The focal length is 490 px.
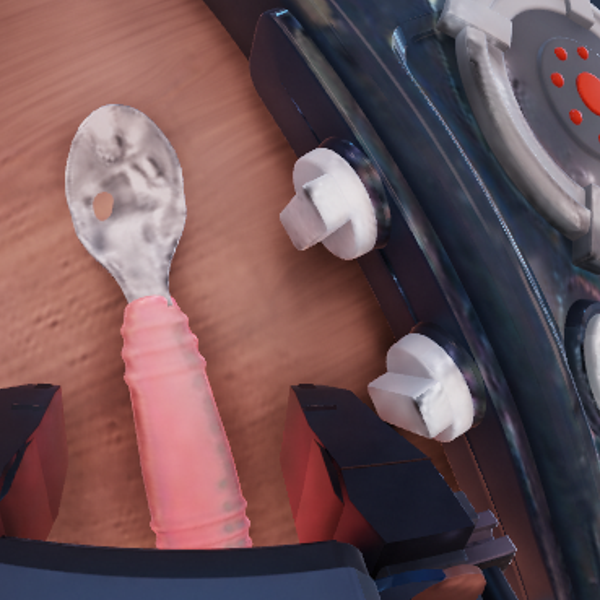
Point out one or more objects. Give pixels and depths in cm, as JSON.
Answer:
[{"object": "spoon", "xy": [130, 148], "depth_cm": 12.2}]

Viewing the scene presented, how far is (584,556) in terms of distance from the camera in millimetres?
92

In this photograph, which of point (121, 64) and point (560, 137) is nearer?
point (560, 137)

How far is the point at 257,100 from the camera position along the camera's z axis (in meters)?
0.136

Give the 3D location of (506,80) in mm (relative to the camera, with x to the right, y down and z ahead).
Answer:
(51, -48, 101)

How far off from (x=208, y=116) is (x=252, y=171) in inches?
0.84

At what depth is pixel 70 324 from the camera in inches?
4.53

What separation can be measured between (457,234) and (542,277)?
23 millimetres

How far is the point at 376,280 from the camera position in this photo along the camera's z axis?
0.409 feet

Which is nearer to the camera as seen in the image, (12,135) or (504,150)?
(504,150)

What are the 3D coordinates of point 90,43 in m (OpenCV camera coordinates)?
(-0.063, -0.080, 0.128)

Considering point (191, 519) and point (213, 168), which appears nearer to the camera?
point (191, 519)

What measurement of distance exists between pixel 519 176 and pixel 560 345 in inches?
1.43

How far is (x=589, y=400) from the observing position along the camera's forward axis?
3.71 inches

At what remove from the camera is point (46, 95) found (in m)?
0.122

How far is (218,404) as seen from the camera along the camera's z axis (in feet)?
0.396

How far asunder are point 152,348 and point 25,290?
1.60 inches

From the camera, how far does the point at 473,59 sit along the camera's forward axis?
0.323ft
